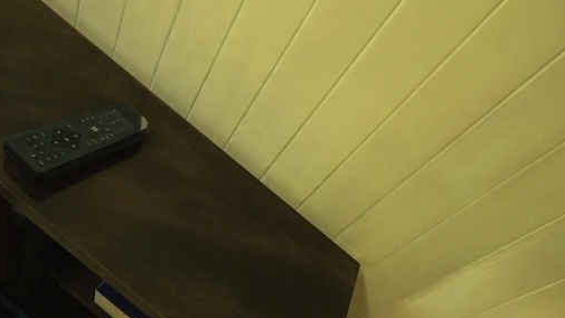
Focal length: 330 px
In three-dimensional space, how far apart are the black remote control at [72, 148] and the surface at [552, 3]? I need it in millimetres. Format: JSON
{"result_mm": 527}
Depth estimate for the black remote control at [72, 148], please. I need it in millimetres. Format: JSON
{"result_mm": 366}
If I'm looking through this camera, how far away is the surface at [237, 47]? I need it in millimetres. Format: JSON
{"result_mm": 486}
